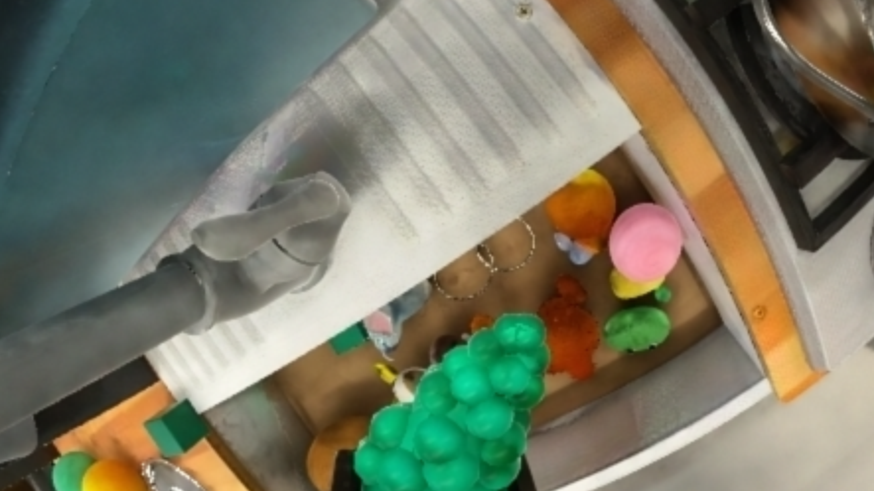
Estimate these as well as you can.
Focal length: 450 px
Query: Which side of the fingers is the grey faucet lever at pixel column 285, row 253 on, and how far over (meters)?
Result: 0.045 m left, approximately.
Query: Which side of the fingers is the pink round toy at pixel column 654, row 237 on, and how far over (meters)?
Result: 0.120 m right, approximately.
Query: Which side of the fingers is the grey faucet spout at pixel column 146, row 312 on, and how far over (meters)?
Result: 0.083 m left, approximately.
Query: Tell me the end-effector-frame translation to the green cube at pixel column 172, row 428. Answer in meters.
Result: The gripper should go 0.153 m left, 0.101 m down and 0.114 m forward.
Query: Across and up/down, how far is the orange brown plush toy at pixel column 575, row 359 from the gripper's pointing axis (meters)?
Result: You'd move 0.086 m right and 0.032 m down.
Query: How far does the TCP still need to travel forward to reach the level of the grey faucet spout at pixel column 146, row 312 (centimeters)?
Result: 2.0 cm or so.
